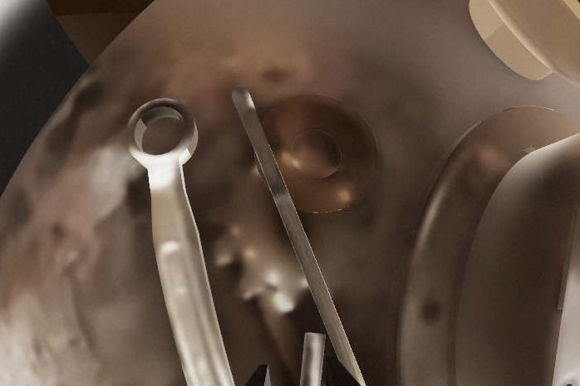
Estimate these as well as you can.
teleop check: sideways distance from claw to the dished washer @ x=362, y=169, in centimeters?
Best guess: 2.7 cm right.
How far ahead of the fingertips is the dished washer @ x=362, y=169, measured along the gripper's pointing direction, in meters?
0.044 m.
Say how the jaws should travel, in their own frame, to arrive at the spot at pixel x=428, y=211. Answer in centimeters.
Shift 4.8 cm right, 5.1 cm up and 2.3 cm forward.
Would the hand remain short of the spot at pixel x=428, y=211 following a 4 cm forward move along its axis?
nope
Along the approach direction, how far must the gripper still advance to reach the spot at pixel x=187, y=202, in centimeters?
It's 2.5 cm.
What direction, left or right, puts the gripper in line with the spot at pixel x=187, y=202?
My answer: left.
